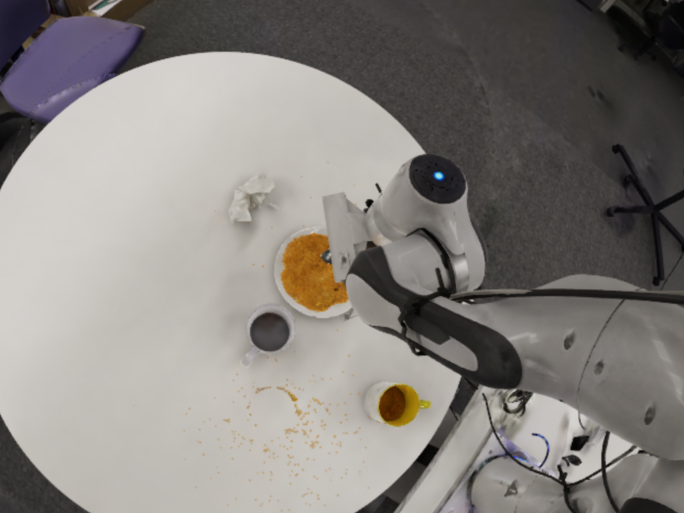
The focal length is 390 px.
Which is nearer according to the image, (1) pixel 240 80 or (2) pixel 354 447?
(2) pixel 354 447

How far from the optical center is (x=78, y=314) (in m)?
0.67

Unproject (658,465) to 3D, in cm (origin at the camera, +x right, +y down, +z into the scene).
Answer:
(25.0, 16.4, 20.1)

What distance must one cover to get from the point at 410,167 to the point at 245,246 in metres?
0.46

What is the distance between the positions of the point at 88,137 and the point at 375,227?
0.74 meters

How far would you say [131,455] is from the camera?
62.0 cm

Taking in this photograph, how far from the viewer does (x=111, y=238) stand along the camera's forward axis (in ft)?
2.38

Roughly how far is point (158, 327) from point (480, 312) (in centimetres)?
62.9

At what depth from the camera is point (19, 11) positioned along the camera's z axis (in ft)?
2.84

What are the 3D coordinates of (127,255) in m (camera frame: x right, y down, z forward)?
(-0.448, 0.002, 0.723)

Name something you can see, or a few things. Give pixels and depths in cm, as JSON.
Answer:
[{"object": "crumpled white trash", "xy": [251, 192], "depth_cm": 77.4}, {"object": "white plate", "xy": [303, 309], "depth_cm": 75.5}, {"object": "white mug", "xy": [406, 404], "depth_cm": 72.4}, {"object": "purple chair", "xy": [88, 50], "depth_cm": 102.5}]

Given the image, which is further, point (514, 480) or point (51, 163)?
point (51, 163)

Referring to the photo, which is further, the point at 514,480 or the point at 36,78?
the point at 36,78

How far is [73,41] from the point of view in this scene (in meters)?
1.02

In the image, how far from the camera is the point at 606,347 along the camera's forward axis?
0.22 metres

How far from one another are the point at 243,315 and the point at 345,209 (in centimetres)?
32.2

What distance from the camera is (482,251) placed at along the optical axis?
0.45 metres

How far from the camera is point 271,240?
797 millimetres
